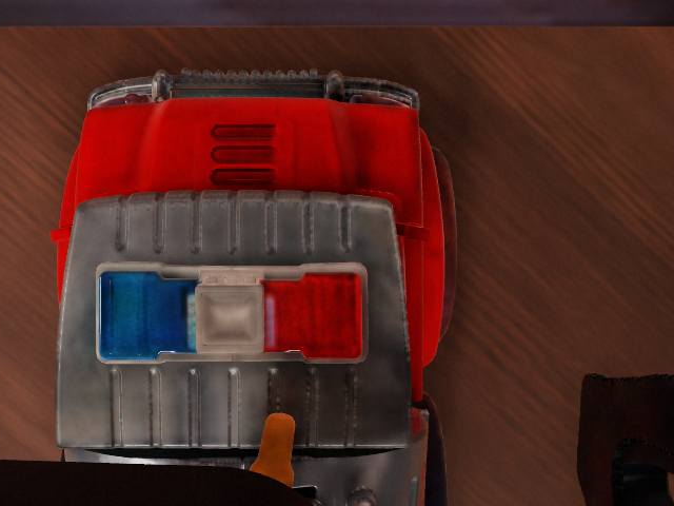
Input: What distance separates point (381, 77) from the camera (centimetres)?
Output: 16.3 centimetres
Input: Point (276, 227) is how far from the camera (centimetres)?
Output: 9.8 centimetres
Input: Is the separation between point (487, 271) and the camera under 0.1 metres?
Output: no
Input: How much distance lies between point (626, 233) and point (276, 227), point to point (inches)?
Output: 3.6 inches
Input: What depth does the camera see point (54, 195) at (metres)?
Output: 0.162 metres
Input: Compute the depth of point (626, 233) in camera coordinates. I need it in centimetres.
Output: 16.6 centimetres
